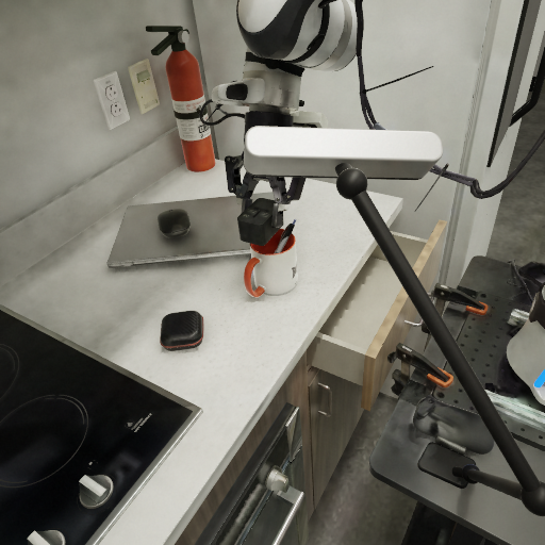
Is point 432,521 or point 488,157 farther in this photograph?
point 432,521

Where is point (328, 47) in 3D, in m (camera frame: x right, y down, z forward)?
(0.071, -0.284, 0.579)

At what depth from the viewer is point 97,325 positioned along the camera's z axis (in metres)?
0.828

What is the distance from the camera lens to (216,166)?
1282 mm

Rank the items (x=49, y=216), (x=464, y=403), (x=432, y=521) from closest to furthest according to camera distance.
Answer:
(x=464, y=403)
(x=49, y=216)
(x=432, y=521)

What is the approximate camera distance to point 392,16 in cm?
93.0

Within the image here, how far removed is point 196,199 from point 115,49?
0.376 metres

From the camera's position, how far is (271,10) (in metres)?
0.515

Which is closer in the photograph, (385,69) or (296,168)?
(296,168)

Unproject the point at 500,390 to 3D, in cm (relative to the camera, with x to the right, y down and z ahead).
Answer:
(38.2, 19.7, 76.6)

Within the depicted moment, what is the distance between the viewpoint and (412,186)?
112.8cm

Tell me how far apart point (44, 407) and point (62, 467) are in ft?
0.381

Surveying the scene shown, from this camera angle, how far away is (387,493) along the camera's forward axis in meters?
1.411

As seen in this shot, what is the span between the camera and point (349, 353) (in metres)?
0.846

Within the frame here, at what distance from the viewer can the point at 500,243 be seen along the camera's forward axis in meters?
2.315

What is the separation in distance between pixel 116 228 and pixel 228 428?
24.27 inches

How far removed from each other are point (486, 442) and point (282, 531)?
1.263 ft
